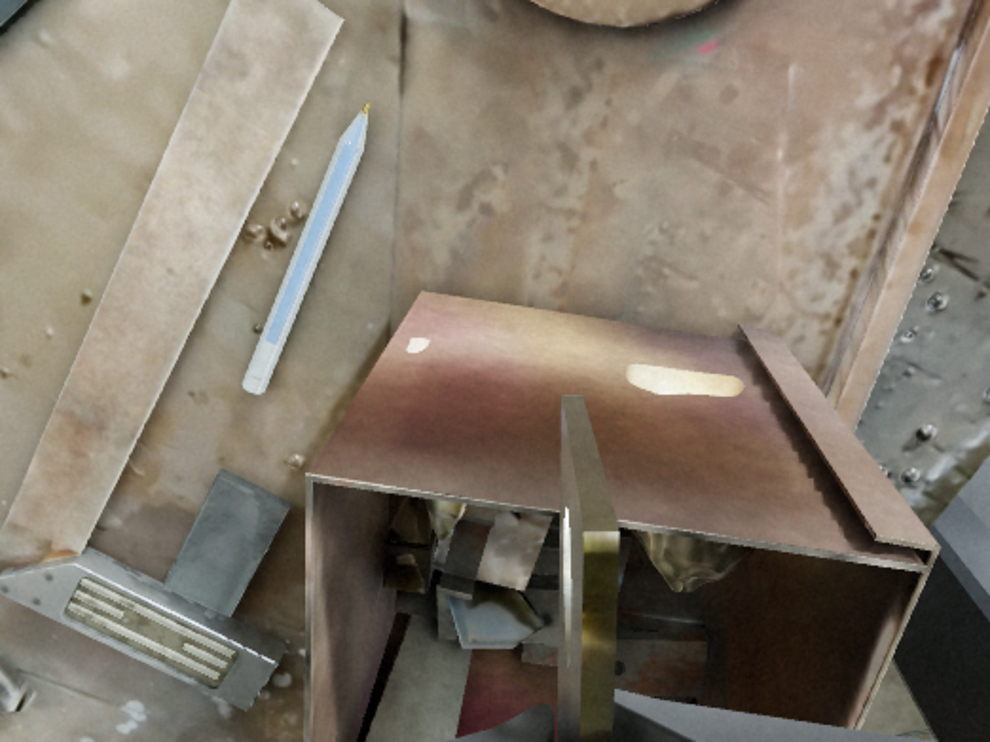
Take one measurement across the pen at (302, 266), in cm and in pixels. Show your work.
True size ≈ 13.7 cm
Endpoints: (252, 392), (369, 101)
Apparent size = √((369 - 252)² + (392 - 101)²) = 314 px
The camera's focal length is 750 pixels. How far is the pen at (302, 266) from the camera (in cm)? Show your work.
Distance from the camera = focal length · true size / apparent size = 750 · 13.7 / 314 = 32.7 cm
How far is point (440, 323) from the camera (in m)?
0.289
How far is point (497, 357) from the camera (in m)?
0.266
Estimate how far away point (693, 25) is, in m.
0.278
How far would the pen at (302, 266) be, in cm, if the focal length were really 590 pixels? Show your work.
Distance from the camera = focal length · true size / apparent size = 590 · 13.7 / 314 = 25.7 cm
